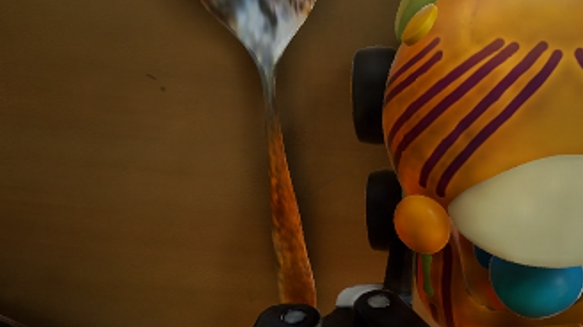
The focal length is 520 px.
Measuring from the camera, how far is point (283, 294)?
0.809 ft

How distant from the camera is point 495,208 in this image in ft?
0.348

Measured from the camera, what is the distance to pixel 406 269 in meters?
0.134

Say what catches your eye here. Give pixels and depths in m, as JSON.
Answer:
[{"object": "orange striped toy car", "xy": [486, 105], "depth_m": 0.103}]

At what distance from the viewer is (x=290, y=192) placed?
0.666 feet

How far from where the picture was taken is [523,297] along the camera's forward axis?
127 millimetres

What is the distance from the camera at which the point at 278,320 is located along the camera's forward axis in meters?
0.113
